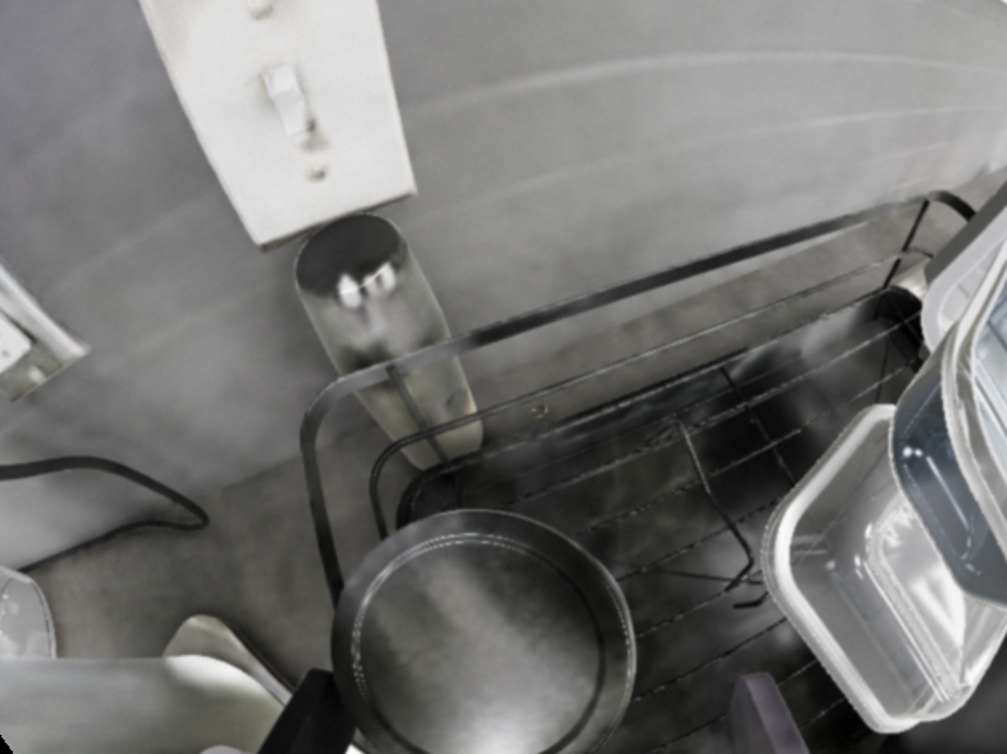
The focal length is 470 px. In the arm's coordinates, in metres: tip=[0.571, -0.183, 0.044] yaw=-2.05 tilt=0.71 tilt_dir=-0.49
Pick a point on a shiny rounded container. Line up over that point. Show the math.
Shiny rounded container: at (371, 265)
Spot straight below the gripper: (550, 645)
Gap right in the image ≈ -0.055 m
Gap up in the image ≈ 0.112 m
Image right, in the arm's axes = (cos(yaw), sin(yaw)) = (cos(-2.05), sin(-2.05)) = (-0.461, -0.887)
Image up, in the arm's axes = (-sin(yaw), cos(yaw)) = (0.887, -0.461)
Move = gap right * image right + gap up * image up = -0.055 * (-0.461, -0.887) + 0.112 * (0.887, -0.461) = (0.125, -0.003) m
Goal = tip + move = (0.571, -0.183) + (0.125, -0.003) = (0.696, -0.186) m
Distance to move = sqrt(0.125^2 + (-0.003)^2) = 0.125 m
Lined up to begin with (within 0.02 m)? 0.125 >= 0.02, so no
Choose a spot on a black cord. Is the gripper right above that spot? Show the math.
Black cord: at (191, 507)
Spot straight below the gripper: (550, 645)
Gap right in the image ≈ -0.211 m
Gap up in the image ≈ 0.047 m
Image right, in the arm's axes = (cos(yaw), sin(yaw)) = (cos(-2.05), sin(-2.05)) = (-0.461, -0.887)
Image up, in the arm's axes = (-sin(yaw), cos(yaw)) = (0.887, -0.461)
Move = gap right * image right + gap up * image up = -0.211 * (-0.461, -0.887) + 0.047 * (0.887, -0.461) = (0.139, 0.165) m
Goal = tip + move = (0.571, -0.183) + (0.139, 0.165) = (0.710, -0.018) m
Distance to move = sqrt(0.139^2 + 0.165^2) = 0.216 m
Lined up (within 0.02 m)? 0.216 >= 0.02, so no
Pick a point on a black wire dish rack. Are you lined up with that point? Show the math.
Black wire dish rack: at (333, 567)
Spot straight below the gripper: (550, 645)
Gap right in the image ≈ -0.066 m
Gap up in the image ≈ 0.024 m
Image right, in the arm's axes = (cos(yaw), sin(yaw)) = (cos(-2.05), sin(-2.05)) = (-0.461, -0.887)
Image up, in the arm's axes = (-sin(yaw), cos(yaw)) = (0.887, -0.461)
Move = gap right * image right + gap up * image up = -0.066 * (-0.461, -0.887) + 0.024 * (0.887, -0.461) = (0.052, 0.047) m
Goal = tip + move = (0.571, -0.183) + (0.052, 0.047) = (0.623, -0.136) m
Distance to move = sqrt(0.052^2 + 0.047^2) = 0.070 m
Lined up (within 0.02 m)? 0.070 >= 0.02, so no
